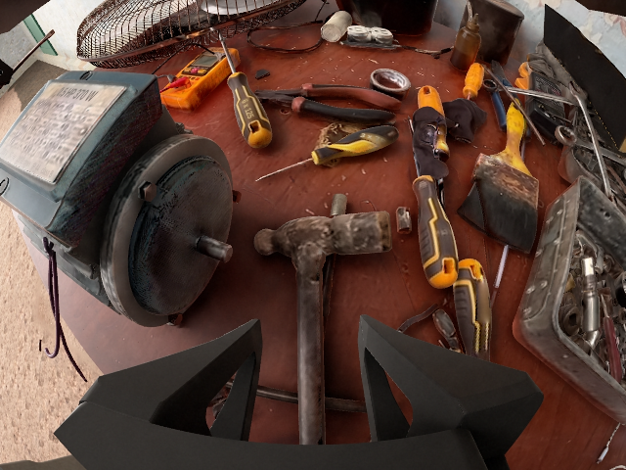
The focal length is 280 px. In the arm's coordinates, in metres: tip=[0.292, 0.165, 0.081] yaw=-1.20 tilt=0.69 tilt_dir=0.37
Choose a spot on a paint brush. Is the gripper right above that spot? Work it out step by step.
Paint brush: at (491, 196)
Going straight down, the gripper lands at: (311, 336)
Error right in the image: about 0.158 m
Error up in the image: about 0.106 m
Image right, in the arm's axes = (cos(yaw), sin(yaw)) = (cos(-1.20), sin(-1.20)) = (0.362, -0.932)
Image up, in the arm's axes = (-sin(yaw), cos(yaw)) = (0.932, 0.362)
Move = error right * image right + error up * image up = 0.158 * (0.362, -0.932) + 0.106 * (0.932, 0.362) = (0.156, -0.109) m
Goal = tip + move = (0.292, 0.165) + (0.156, -0.109) = (0.448, 0.056) m
Distance to move = sqrt(0.156^2 + (-0.109)^2) = 0.190 m
Lined up (within 0.02 m)? 0.190 >= 0.02, so no
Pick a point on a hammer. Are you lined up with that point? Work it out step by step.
Hammer: at (356, 231)
Going straight down, the gripper lands at: (311, 336)
Error right in the image: about 0.029 m
Error up in the image: about 0.063 m
Image right, in the arm's axes = (cos(yaw), sin(yaw)) = (cos(-1.20), sin(-1.20)) = (0.362, -0.932)
Image up, in the arm's axes = (-sin(yaw), cos(yaw)) = (0.932, 0.362)
Move = error right * image right + error up * image up = 0.029 * (0.362, -0.932) + 0.063 * (0.932, 0.362) = (0.069, -0.004) m
Goal = tip + move = (0.292, 0.165) + (0.069, -0.004) = (0.361, 0.161) m
Distance to move = sqrt(0.069^2 + (-0.004)^2) = 0.069 m
Lined up (within 0.02 m)? 0.069 >= 0.02, so no
